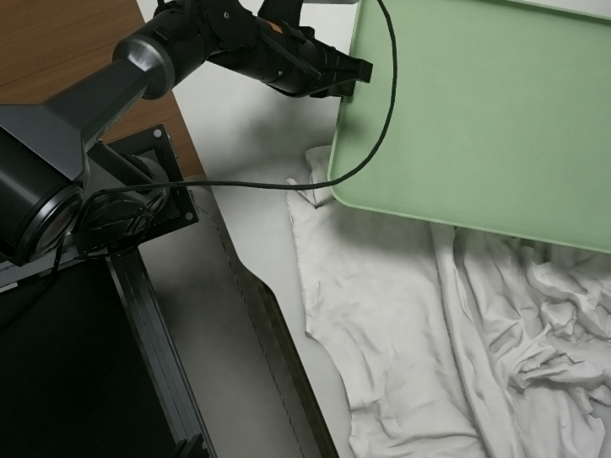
* **pixel (513, 447) z-depth (inches):** 42.4
* **lens-to-pixel (446, 251) distance (inches):** 42.0
* **camera range to pixel (83, 231) (inches):** 41.9
* **more distant: pixel (9, 6) or pixel (196, 118):** pixel (9, 6)
